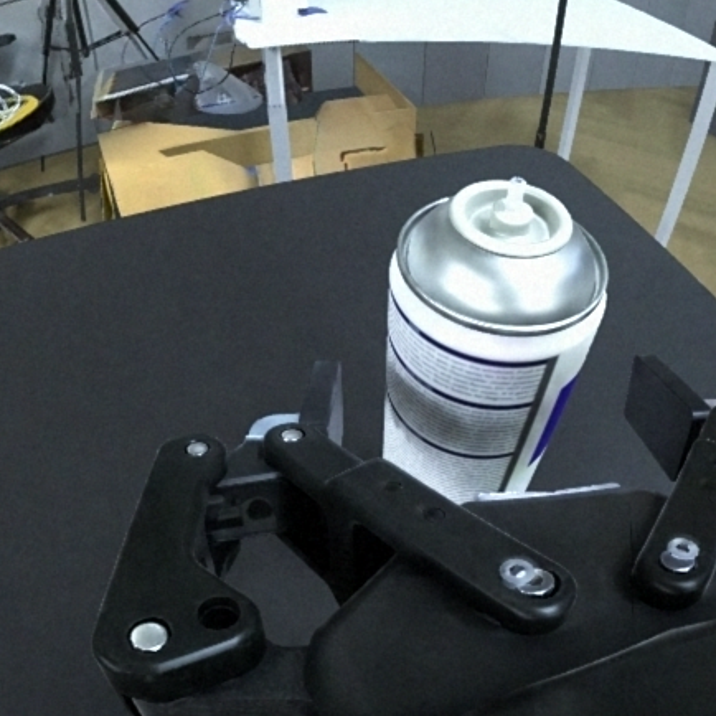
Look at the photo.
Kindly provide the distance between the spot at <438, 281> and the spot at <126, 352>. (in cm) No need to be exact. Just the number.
27
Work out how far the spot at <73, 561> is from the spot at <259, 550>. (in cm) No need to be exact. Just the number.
10
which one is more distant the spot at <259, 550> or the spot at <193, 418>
spot at <193, 418>
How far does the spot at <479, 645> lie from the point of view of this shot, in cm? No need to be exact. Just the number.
7
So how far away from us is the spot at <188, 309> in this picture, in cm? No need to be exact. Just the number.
37
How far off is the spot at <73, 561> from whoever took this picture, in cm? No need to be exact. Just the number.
25
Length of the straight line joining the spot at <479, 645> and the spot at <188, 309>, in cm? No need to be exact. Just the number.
33
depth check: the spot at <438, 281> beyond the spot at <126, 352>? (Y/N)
N.
